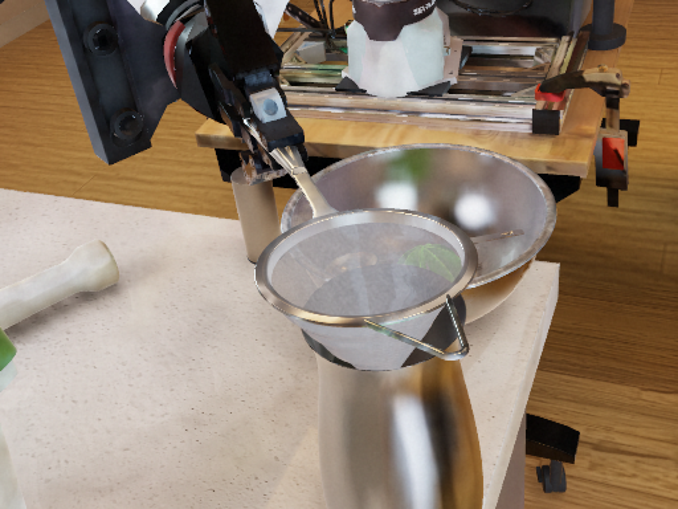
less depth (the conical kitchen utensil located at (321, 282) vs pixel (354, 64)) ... The conical kitchen utensil located at (321, 282)
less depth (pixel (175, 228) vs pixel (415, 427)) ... Pixel (415, 427)
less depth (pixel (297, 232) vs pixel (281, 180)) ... Pixel (297, 232)
